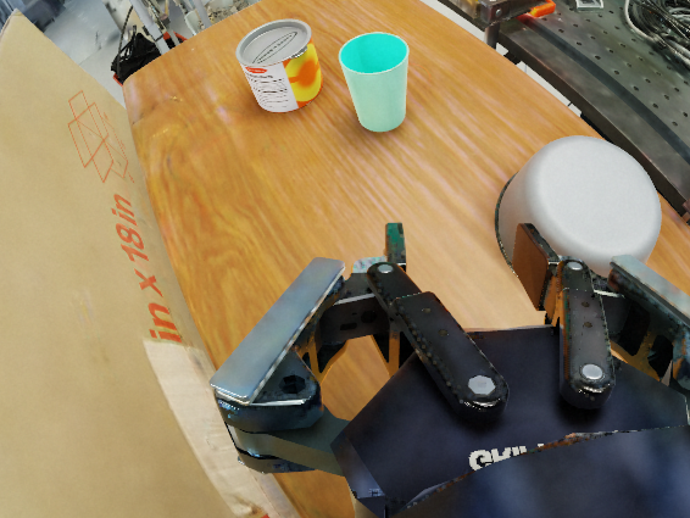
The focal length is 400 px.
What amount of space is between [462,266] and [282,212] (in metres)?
0.13

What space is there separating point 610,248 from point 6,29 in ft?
1.78

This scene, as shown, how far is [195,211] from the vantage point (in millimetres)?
303

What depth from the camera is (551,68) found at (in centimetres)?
31.1

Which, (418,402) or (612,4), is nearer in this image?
(418,402)

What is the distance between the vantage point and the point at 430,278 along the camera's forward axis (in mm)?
249

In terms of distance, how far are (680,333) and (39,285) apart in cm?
28.6

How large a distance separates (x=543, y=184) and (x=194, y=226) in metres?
0.25

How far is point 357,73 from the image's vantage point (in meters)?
0.24

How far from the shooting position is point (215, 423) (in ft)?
0.79

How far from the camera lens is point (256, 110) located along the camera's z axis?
1.101 ft

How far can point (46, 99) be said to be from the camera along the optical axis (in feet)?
0.92

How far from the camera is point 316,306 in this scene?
10.5cm

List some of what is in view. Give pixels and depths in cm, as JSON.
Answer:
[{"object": "coiled black cable", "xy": [657, 5], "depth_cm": 26.8}, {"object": "green cup", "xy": [378, 87], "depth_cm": 24.9}, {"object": "black orange clamp", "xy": [543, 5], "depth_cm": 32.0}]

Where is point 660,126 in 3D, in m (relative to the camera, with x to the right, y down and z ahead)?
(0.280, -0.116, 0.260)

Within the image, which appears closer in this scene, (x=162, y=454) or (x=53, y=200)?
(x=162, y=454)

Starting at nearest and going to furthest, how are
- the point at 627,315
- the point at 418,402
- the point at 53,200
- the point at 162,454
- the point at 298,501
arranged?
the point at 418,402 → the point at 627,315 → the point at 162,454 → the point at 298,501 → the point at 53,200

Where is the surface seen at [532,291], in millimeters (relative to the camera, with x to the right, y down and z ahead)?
(72, 14, 141)
